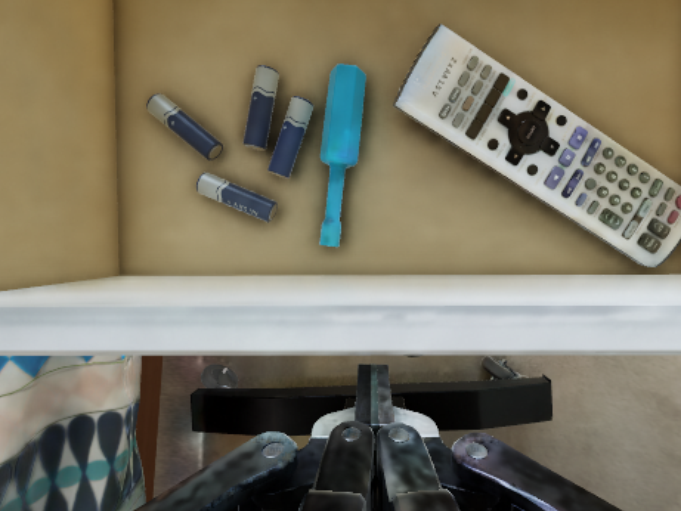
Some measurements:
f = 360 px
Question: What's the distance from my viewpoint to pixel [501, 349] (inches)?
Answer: Maybe 4.6 inches.

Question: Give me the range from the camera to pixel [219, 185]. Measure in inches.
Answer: About 8.9 inches.

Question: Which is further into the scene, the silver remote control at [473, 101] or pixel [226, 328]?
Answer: The silver remote control at [473, 101], it's more distant.

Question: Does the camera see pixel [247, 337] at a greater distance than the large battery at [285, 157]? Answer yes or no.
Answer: No

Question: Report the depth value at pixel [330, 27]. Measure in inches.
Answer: It's 9.0 inches away.

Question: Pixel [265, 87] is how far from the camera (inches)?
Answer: It's roughly 8.7 inches from the lens.

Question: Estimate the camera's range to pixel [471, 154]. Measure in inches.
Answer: 8.0 inches or so.

